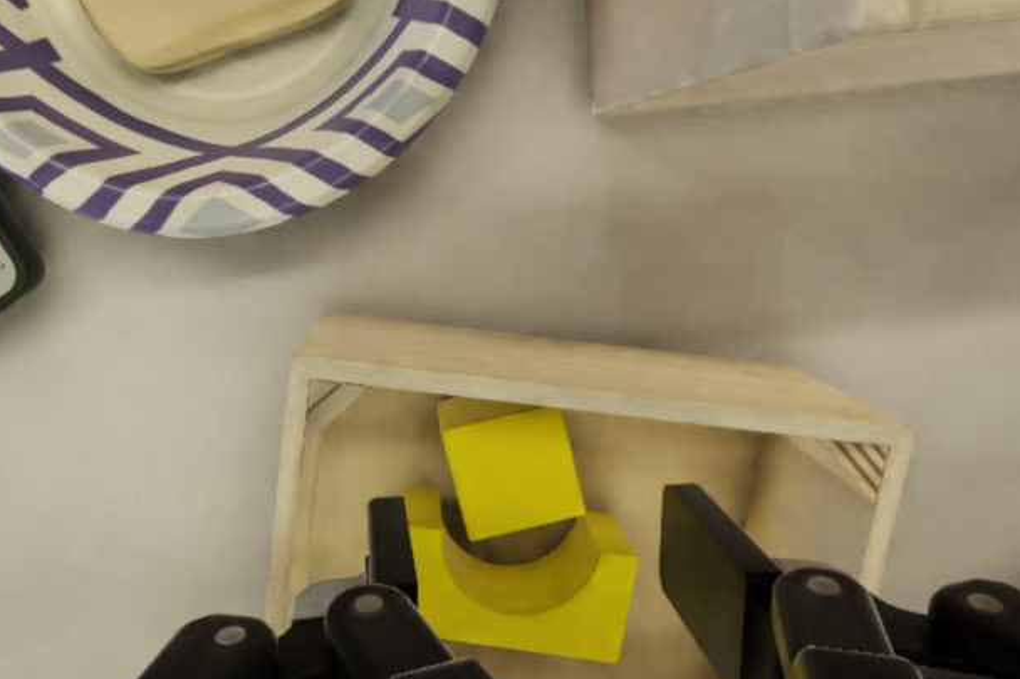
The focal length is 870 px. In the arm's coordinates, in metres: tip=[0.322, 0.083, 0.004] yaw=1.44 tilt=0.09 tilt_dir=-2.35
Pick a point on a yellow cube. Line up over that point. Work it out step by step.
Yellow cube: pixel (527, 480)
Where the gripper would land: (506, 453)
Offset right in the image ≈ 0.005 m
Offset up in the image ≈ -0.006 m
Image right, in the arm's axes = (cos(yaw), sin(yaw)) = (cos(1.44), sin(1.44)) = (0.130, 0.991)
Image up, in the arm's axes = (-sin(yaw), cos(yaw)) = (-0.991, 0.130)
Move = offset right * image right + offset up * image up = 0.005 * (0.130, 0.991) + (-0.006) * (-0.991, 0.130) = (0.007, 0.004) m
New position = tip + move = (0.322, 0.083) + (0.007, 0.004) = (0.329, 0.087) m
Distance to move = sqrt(0.007^2 + 0.004^2) = 0.008 m
Lined up before moving (within 0.02 m)? 0.008 < 0.02, so yes
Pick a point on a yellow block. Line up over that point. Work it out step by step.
Yellow block: pixel (465, 601)
Where the gripper would land: (506, 453)
Offset right in the image ≈ -0.010 m
Offset up in the image ≈ -0.039 m
Image right, in the arm's axes = (cos(yaw), sin(yaw)) = (cos(1.44), sin(1.44)) = (0.130, 0.991)
Image up, in the arm's axes = (-sin(yaw), cos(yaw)) = (-0.991, 0.130)
Move = offset right * image right + offset up * image up = -0.010 * (0.130, 0.991) + (-0.039) * (-0.991, 0.130) = (0.037, -0.015) m
New position = tip + move = (0.322, 0.083) + (0.037, -0.015) = (0.359, 0.068) m
Distance to move = sqrt(0.037^2 + (-0.015)^2) = 0.040 m
Lined up before moving (within 0.02 m)? 0.040 >= 0.02, so no
